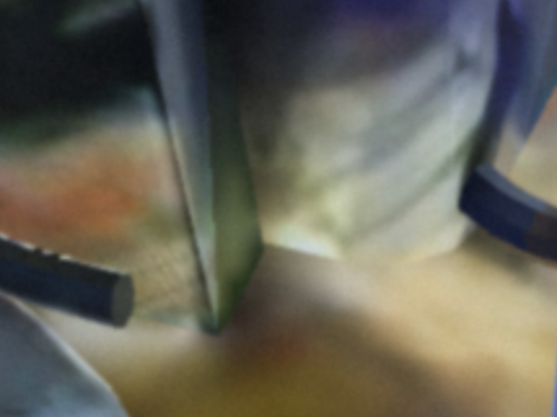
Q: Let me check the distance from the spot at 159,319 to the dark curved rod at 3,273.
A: 6.8 cm.
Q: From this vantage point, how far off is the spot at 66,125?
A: 51.5 cm.
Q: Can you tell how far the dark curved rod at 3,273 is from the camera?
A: 50.6 cm.
